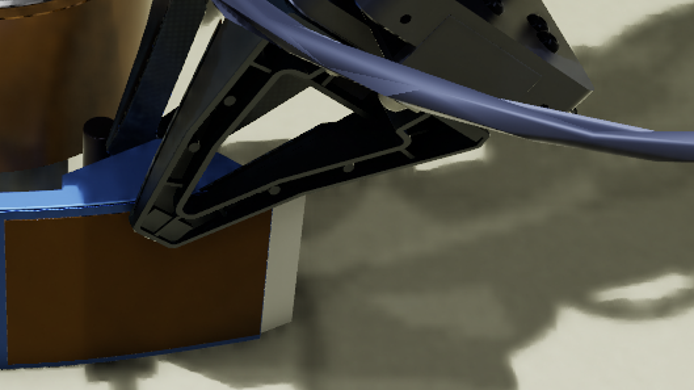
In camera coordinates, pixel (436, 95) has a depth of 34.7 cm.
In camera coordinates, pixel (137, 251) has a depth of 49.1 cm.
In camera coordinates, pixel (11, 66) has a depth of 49.8 cm.
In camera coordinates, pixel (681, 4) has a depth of 65.2 cm.
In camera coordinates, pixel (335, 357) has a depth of 52.4 cm.
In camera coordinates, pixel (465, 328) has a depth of 53.6 cm.
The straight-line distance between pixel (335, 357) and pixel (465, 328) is 3.7 cm.
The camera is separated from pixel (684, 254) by 56.6 cm.
